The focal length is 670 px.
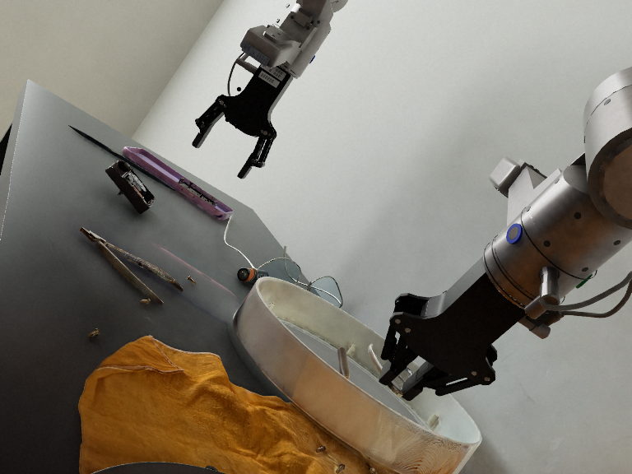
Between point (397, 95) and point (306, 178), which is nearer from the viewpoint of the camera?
point (397, 95)

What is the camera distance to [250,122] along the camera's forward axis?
0.879 metres

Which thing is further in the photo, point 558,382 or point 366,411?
point 558,382

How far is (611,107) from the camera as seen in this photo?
1.213 ft

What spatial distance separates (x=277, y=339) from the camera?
1.548 feet

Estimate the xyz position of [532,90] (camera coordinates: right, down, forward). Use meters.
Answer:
(0.245, -0.165, 0.758)

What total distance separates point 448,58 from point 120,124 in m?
1.461

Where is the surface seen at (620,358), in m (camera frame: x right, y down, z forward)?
(0.238, 0.095, 0.524)

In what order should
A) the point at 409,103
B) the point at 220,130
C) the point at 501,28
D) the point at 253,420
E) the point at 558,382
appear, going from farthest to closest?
1. the point at 220,130
2. the point at 409,103
3. the point at 501,28
4. the point at 558,382
5. the point at 253,420

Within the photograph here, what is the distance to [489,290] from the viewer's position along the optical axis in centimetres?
45.0

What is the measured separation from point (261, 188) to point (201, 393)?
0.831 m

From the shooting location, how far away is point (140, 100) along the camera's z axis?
213.4cm

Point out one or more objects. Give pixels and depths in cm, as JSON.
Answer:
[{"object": "wire rimmed eyeglasses", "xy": [327, 291], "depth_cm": 73.3}, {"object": "metal nippers", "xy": [120, 266], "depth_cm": 49.2}, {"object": "dark clock movement", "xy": [134, 195], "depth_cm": 65.7}, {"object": "dark pointed rod", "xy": [123, 158], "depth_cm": 83.4}]

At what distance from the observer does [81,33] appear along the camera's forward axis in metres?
2.010

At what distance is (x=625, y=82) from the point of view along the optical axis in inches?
15.02

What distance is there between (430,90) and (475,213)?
0.851ft

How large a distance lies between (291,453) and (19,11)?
1932 millimetres

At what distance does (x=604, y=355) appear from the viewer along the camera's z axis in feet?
1.756
